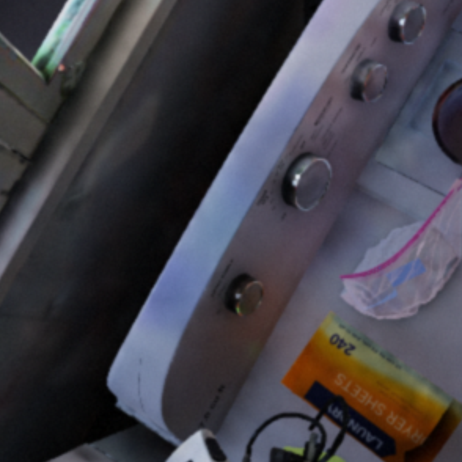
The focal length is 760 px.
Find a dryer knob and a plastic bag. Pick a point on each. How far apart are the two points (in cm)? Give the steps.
Dryer knob: pixel (245, 296), depth ≈ 90.5 cm
Plastic bag: pixel (407, 272), depth ≈ 90.4 cm
Offset in the image plane ≈ 19.5 cm
Depth offset = 90.5 − 90.4 = 0.1 cm
Total distance = √(offset in the image plane² + depth offset²) = √(19.5² + 0.1²) = 19.5 cm
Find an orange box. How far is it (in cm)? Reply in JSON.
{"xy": [409, 445], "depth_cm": 82.5}
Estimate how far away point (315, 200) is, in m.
0.93
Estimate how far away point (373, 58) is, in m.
0.94
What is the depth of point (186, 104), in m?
1.32
